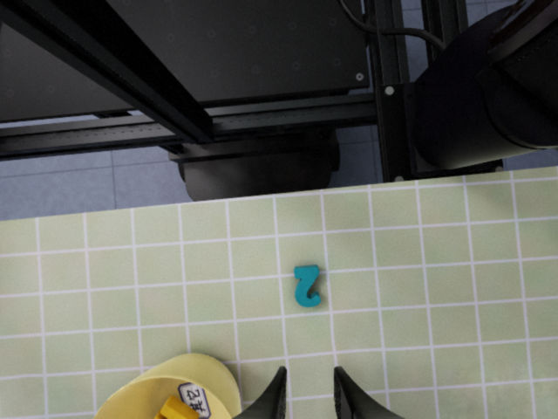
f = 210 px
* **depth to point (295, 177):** 76.3 cm.
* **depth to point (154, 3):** 27.5 cm.
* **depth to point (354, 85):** 24.6 cm.
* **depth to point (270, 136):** 70.5 cm.
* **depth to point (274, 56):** 25.8 cm.
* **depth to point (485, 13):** 87.2 cm.
